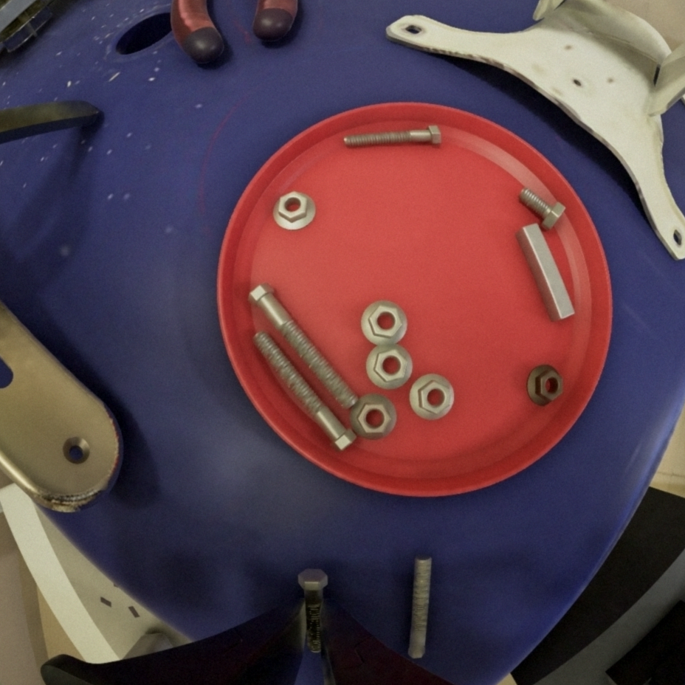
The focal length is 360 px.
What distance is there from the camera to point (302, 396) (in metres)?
0.102

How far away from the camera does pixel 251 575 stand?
10.4 cm

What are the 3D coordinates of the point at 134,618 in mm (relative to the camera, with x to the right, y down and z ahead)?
(-123, 160, 143)

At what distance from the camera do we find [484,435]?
0.346 ft

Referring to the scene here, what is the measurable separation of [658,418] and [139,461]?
0.203 m

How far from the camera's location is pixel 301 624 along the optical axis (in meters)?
0.077

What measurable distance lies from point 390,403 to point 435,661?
4.29 inches

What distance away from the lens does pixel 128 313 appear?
113mm

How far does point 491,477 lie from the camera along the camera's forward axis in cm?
9.5

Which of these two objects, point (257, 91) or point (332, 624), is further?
point (257, 91)

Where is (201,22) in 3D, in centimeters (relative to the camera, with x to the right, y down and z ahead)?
(-6.4, -14.6, 11.0)

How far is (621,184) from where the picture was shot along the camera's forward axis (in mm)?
118

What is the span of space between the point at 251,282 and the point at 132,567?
0.385 feet

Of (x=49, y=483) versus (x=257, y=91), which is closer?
(x=49, y=483)

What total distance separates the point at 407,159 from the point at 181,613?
7.46 inches

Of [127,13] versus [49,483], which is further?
[127,13]

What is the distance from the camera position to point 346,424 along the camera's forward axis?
0.106m
